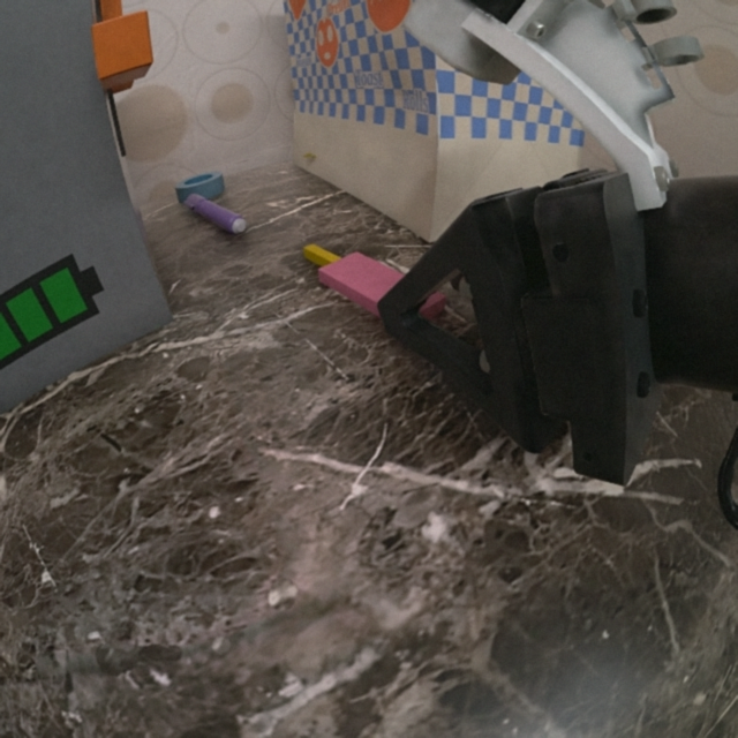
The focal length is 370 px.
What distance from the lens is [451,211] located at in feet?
0.718

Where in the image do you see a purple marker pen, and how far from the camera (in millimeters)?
[236,227], 239 millimeters

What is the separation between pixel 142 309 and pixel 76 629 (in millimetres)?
145

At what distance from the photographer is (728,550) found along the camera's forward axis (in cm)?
7.7

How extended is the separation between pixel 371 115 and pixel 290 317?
18.2 cm

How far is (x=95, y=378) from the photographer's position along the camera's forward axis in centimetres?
14.6

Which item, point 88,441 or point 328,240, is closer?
point 88,441

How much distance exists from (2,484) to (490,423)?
0.212 m

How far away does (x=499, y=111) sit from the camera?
0.619ft

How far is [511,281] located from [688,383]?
0.054m

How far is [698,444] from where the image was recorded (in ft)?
0.365

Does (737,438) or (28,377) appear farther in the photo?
(28,377)

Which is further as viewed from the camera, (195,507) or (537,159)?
(537,159)

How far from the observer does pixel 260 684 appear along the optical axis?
0.221 feet

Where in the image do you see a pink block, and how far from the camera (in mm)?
[349,279], 181 mm

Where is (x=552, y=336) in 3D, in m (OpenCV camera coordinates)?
(0.035, -0.006, 0.064)

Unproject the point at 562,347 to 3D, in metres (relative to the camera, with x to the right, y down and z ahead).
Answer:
(0.037, -0.004, 0.063)

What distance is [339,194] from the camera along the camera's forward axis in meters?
0.303

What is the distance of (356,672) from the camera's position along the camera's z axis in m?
0.071
